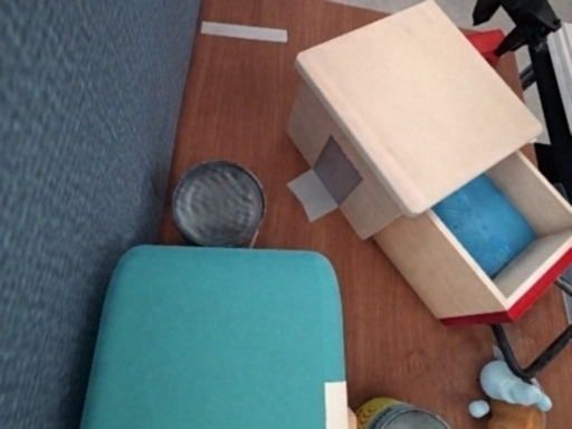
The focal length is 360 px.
Operator: Give the depth of the grey tape at <326, 196> relative to the camera. Roughly is fine.
Robot: That's 0.35 meters.
Operator: Please give distance of the spot at pixel <228, 335> from the grey tape at <326, 196>. Roughly is fine.
Robot: Close to 0.22 meters.
Operator: How far would I have to move to get from the wooden drawer box at <390, 118> to the spot at pixel <382, 213> in a straight line? Roughly is fine.
Robot: Looks like 0.07 meters.
Operator: distance from camera to the spot at pixel <228, 335>? Roughly is fine.
Robot: Its depth is about 0.15 meters.
Operator: is the camera less than 0.1 meters away from the spot at pixel <382, 213>
True or false?
Robot: False
Operator: From this vantage point, how far off is the spot at pixel <518, 428>? Roughly is fine.
Robot: 0.28 meters.
Operator: The wooden drawer box at <390, 118> closer than 0.47 meters to the lens? True or false?
Robot: True
Operator: Tell me how far it is between the spot at pixel <46, 9> and the spot at pixel <439, 221>. Roughly is fine.
Robot: Close to 0.25 meters.
